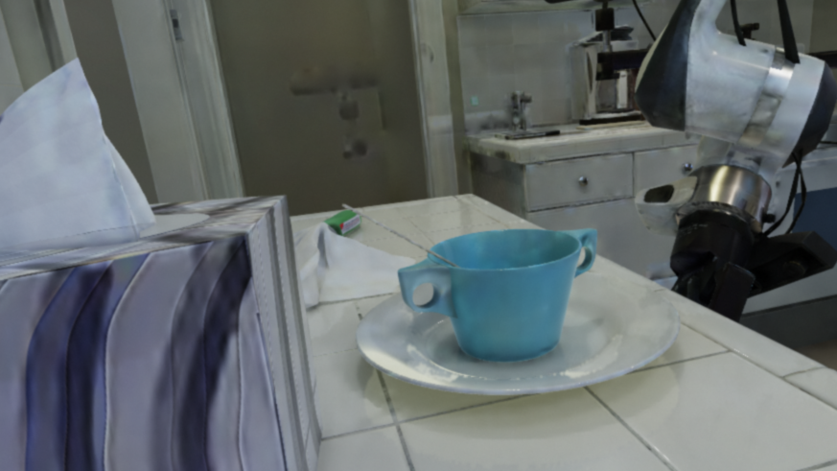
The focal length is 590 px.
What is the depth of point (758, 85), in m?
0.548
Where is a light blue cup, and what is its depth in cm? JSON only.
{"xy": [501, 316], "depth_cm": 34.9}
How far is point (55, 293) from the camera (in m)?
0.189
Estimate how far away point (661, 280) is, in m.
2.109
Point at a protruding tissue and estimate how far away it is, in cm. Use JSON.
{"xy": [33, 185], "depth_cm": 22.5}
